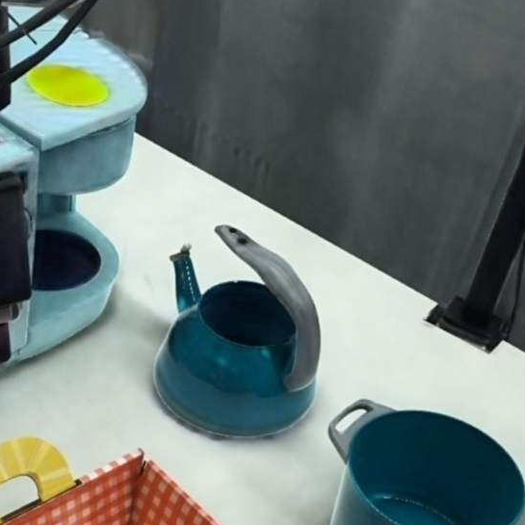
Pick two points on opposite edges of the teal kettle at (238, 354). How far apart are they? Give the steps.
True span ≈ 14.5 cm
Endpoints: (227, 436), (255, 240)
Span in pixels = √((255 - 227)² + (436 - 240)²) = 198 px
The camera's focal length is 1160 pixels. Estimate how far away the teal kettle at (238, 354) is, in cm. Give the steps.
Depth = focal length · true span / span in pixels = 1160 · 14.5 / 198 = 84.9 cm
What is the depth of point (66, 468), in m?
0.68
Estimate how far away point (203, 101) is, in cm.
144.8
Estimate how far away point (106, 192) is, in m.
1.10
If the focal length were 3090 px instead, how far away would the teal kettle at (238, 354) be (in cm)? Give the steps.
Depth = focal length · true span / span in pixels = 3090 · 14.5 / 198 = 226.3 cm
